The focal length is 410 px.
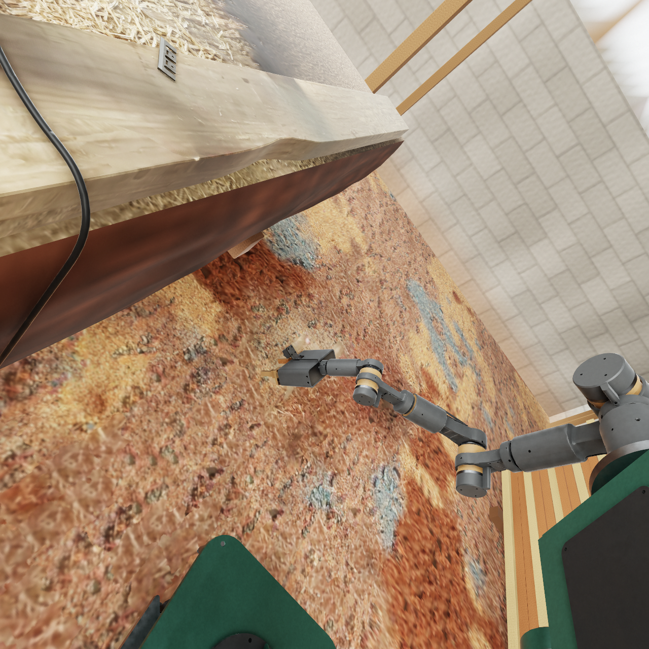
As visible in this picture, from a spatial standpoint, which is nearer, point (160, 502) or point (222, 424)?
point (160, 502)

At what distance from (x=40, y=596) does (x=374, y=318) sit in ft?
7.166

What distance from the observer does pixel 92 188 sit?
1.262ft

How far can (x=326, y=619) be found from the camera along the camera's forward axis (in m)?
1.391

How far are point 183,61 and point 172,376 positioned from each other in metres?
1.013

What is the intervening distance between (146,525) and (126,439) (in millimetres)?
239

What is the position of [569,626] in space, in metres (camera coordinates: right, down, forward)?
(0.274, 0.339, 0.463)

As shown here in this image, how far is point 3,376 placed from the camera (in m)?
1.030

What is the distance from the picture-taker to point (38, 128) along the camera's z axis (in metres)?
0.352

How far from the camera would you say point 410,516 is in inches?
79.22

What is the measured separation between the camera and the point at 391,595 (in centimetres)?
166.9

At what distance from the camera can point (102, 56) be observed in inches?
18.26

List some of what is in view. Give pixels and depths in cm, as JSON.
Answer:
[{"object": "black power cord", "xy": [83, 194], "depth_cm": 34.7}, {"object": "grey slotted planer blade", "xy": [172, 65], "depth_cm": 56.3}]

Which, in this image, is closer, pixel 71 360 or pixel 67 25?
pixel 67 25

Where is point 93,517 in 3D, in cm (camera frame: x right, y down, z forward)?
(-57.7, 48.2, 102.9)

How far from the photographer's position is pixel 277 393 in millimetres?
1709

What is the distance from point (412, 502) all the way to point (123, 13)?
7.000 feet

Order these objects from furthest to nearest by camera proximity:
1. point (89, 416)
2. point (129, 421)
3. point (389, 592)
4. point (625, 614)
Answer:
1. point (389, 592)
2. point (129, 421)
3. point (89, 416)
4. point (625, 614)
